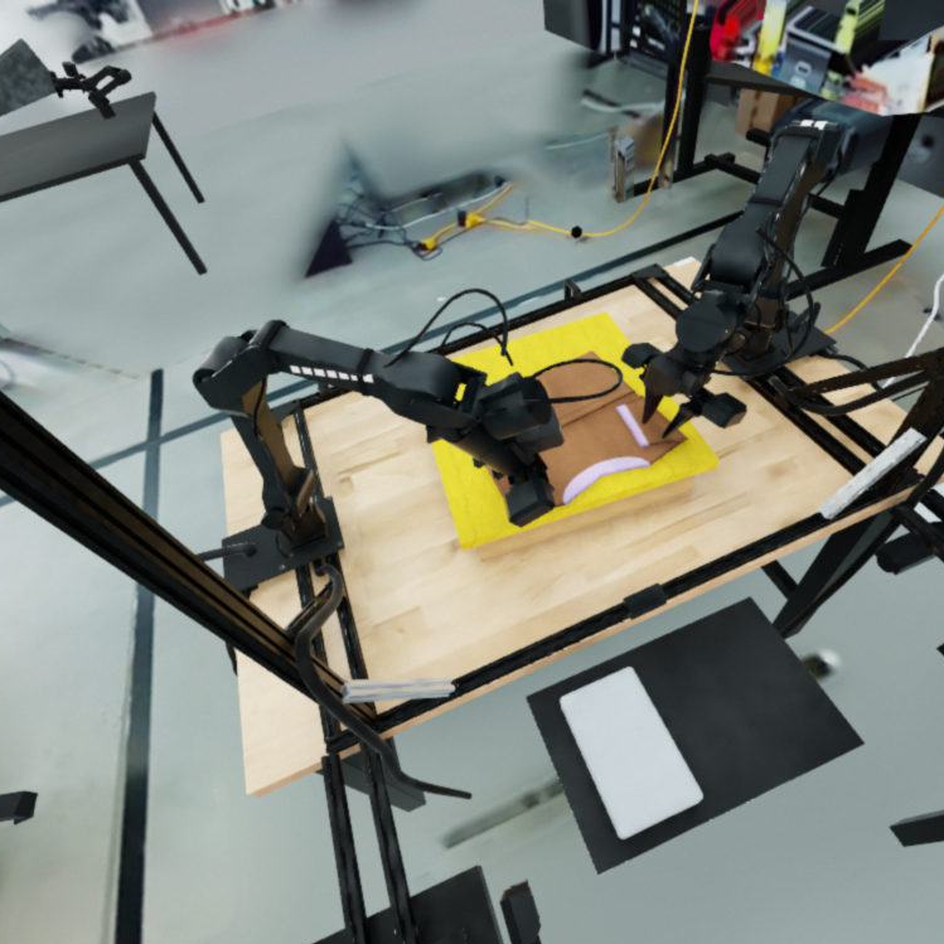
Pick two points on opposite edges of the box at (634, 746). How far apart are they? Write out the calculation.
Real span ≈ 11.0 cm
Edges: (588, 769), (667, 731)
Span in pixels = √((667 − 588)² + (769 − 731)²) = 88 px
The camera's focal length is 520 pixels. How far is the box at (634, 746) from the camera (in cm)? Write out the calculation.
Distance from the camera = focal length × real span ÷ span in pixels = 520 × 11.0 ÷ 88 = 65.0 cm
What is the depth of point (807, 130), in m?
0.66
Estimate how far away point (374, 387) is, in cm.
58.5
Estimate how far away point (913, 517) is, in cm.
80.2
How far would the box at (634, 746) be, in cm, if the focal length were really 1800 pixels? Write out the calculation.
Distance from the camera = focal length × real span ÷ span in pixels = 1800 × 11.0 ÷ 88 = 225.0 cm
